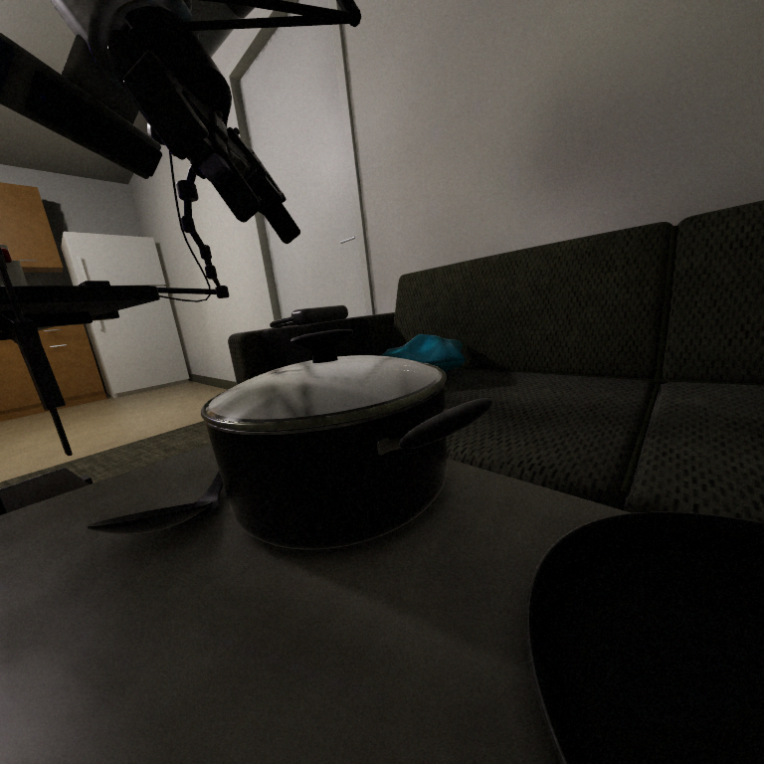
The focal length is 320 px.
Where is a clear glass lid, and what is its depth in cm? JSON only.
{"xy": [286, 408], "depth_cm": 22.1}
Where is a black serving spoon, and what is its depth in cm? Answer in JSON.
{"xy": [186, 510], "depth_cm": 27.3}
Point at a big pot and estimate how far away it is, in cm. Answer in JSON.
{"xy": [340, 477], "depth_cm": 21.9}
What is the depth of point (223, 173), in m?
0.232
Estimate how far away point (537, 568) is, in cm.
16.4
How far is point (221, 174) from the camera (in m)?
0.233
